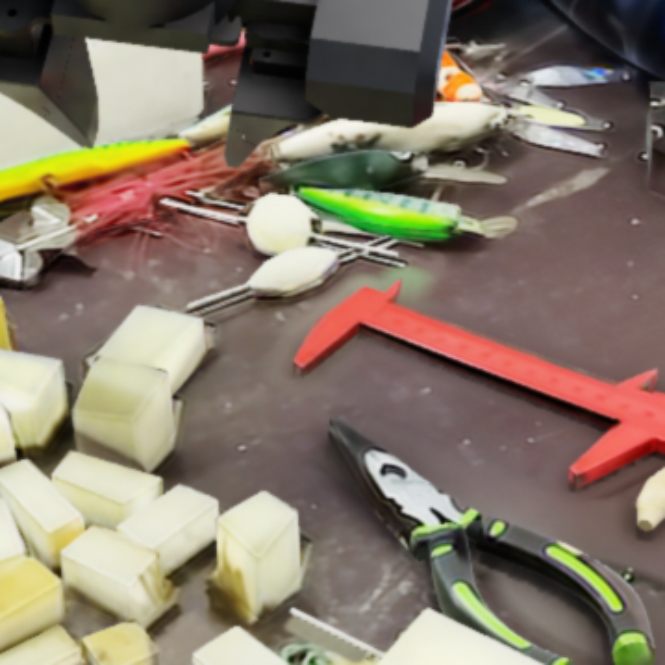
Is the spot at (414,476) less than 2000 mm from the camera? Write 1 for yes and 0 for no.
1
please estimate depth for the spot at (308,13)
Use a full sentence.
The image puts the spot at (308,13) at a depth of 834 mm.
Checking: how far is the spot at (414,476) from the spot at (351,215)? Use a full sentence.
Going straight from the spot at (414,476) to the spot at (351,215) covers 175 mm.
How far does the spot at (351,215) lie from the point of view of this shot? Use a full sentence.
The camera is separated from the spot at (351,215) by 1078 mm.
